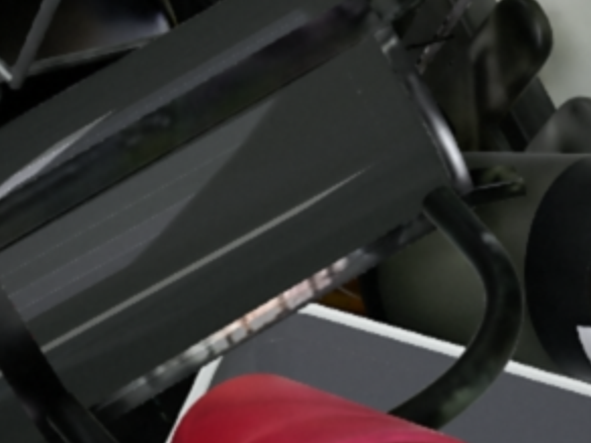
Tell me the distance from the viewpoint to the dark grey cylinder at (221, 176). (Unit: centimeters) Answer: 75.6 centimeters.
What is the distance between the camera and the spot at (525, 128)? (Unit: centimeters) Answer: 93.9 centimeters.
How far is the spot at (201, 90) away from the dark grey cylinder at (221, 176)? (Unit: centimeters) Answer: 2.6 centimeters.
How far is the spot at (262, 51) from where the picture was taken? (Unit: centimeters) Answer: 76.1 centimeters.
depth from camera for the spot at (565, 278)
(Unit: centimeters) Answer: 78.6 centimeters.
